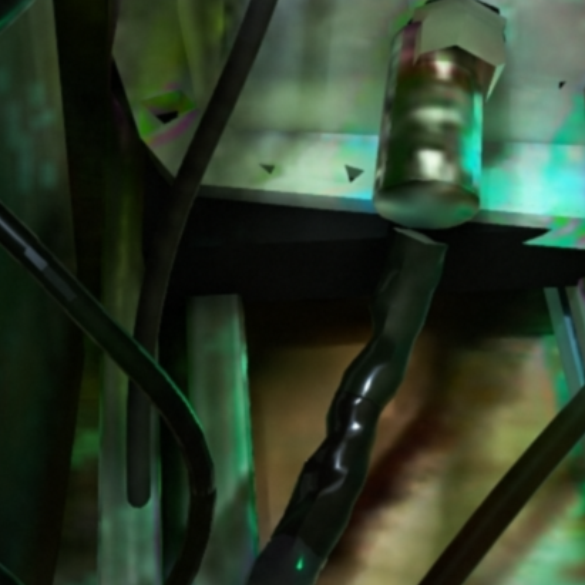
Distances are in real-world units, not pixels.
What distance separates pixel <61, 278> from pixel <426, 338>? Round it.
25 cm.
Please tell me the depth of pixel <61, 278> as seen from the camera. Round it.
15 cm.
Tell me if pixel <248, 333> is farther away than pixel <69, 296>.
Yes.
